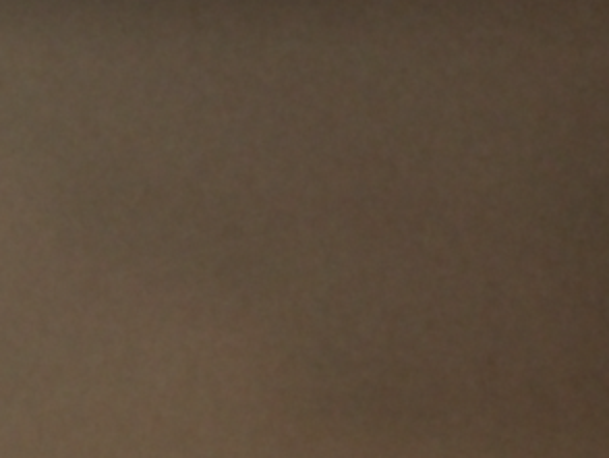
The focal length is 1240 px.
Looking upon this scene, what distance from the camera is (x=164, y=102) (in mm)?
83

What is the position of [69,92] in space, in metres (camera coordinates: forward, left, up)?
(0.083, 0.016, 0.009)

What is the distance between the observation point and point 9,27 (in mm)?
82

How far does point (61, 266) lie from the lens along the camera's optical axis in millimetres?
84

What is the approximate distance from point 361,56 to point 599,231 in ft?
0.067

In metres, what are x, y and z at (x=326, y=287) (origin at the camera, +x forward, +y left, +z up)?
(0.085, -0.001, -0.004)

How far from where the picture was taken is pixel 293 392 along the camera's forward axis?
0.283 feet

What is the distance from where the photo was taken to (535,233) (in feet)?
0.282

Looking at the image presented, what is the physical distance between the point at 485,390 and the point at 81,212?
0.100ft

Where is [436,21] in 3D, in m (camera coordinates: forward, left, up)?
(0.084, -0.009, 0.014)

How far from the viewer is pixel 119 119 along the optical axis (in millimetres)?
83

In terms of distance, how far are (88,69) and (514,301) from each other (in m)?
0.033

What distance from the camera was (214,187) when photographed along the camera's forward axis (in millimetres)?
84

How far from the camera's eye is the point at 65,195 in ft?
0.275

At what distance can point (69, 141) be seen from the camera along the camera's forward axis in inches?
3.28
